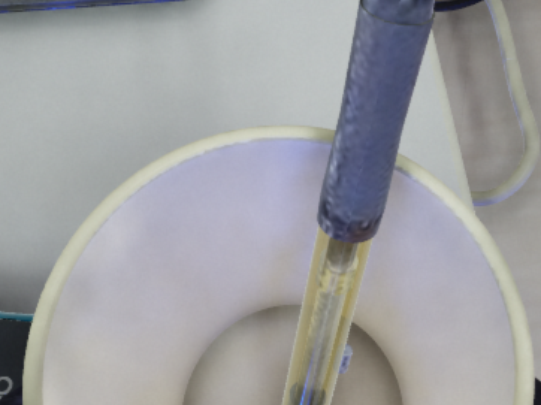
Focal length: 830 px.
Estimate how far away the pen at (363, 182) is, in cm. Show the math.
Real span ≈ 1.1 cm
Opposite edges: (324, 175), (389, 188)
Span in pixels = sqrt((389 - 324)^2 + (188 - 175)^2) = 66 px
Distance = focal length * real span / span in pixels = 830 * 1.1 / 66 = 13.8 cm
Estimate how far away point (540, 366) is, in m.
0.298
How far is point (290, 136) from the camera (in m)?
0.142
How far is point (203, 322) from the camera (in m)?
0.190
